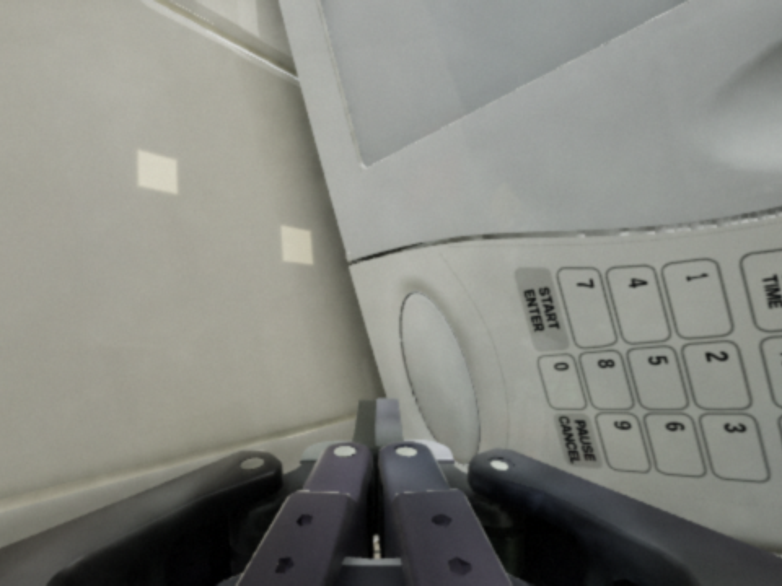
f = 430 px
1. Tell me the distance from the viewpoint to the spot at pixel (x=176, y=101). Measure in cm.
Around 14.4 centimetres
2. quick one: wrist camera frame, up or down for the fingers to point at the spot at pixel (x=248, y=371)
Up
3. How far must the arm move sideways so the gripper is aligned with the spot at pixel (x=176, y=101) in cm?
6.8 centimetres left
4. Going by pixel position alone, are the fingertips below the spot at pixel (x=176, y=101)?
Yes
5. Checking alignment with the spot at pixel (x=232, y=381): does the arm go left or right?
Left
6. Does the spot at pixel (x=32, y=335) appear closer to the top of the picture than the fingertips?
Yes
